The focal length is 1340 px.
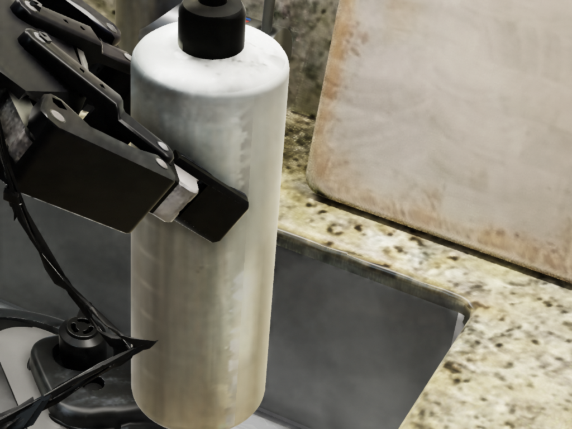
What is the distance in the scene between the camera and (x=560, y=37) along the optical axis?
730 millimetres

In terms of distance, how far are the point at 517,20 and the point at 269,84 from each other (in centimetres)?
28.6

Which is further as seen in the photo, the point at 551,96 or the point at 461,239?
the point at 461,239

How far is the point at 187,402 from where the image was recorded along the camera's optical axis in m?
0.57

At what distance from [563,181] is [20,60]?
0.39 meters

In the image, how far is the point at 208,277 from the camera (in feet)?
1.73

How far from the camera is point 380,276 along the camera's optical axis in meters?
0.78

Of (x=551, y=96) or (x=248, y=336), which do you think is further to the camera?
(x=551, y=96)

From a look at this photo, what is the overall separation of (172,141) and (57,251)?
0.42 metres

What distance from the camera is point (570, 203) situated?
2.483 feet

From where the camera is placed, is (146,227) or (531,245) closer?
(146,227)

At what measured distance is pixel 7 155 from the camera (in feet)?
1.22

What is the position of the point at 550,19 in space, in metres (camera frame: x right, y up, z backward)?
(0.144, 0.106, -0.729)

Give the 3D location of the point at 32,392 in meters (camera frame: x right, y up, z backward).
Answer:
(-0.154, -0.108, -0.814)

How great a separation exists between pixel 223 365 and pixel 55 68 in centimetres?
15.6

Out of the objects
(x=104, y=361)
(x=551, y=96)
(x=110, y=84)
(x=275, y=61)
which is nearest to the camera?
(x=104, y=361)

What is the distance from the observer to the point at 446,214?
792mm

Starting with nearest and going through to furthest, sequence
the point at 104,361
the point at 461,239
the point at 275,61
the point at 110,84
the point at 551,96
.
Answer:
the point at 104,361
the point at 275,61
the point at 110,84
the point at 551,96
the point at 461,239

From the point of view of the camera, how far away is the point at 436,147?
2.562 feet

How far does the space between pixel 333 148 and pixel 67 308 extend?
9.35 inches

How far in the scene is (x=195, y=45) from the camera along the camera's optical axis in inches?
19.27

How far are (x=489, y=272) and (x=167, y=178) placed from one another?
363 millimetres

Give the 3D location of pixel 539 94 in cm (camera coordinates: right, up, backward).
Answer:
(14.1, 6.7, -74.5)
